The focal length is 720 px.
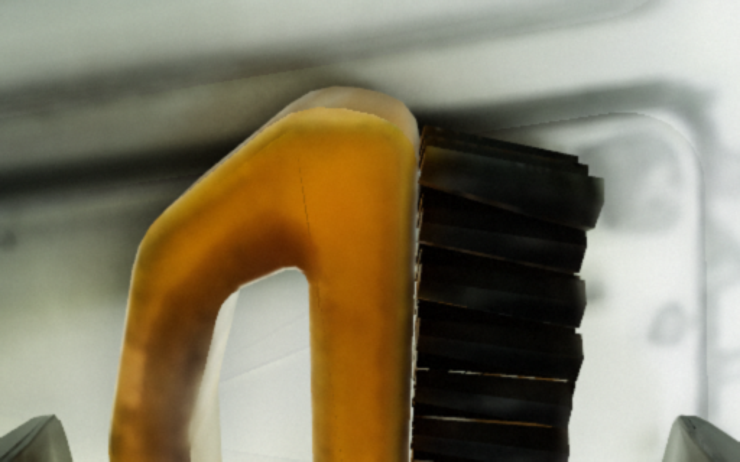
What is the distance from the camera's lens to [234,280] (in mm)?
86

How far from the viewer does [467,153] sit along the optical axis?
0.083m

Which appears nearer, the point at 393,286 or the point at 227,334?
the point at 393,286

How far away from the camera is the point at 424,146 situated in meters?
0.086

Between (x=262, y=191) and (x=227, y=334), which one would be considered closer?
(x=262, y=191)

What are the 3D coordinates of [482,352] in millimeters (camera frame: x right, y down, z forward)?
(14, 15, 90)

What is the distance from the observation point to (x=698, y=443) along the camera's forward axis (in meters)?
0.090

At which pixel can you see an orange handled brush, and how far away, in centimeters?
[349,195], 8.1 centimeters

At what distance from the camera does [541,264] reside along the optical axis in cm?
8.5

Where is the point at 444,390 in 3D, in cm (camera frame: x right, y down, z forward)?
(1.0, 2.0, 9.2)

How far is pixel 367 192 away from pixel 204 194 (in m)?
0.019

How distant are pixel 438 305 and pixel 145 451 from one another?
4.4 cm

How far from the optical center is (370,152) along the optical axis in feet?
0.260

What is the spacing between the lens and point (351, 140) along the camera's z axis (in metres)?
0.079

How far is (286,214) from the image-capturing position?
8.3 cm
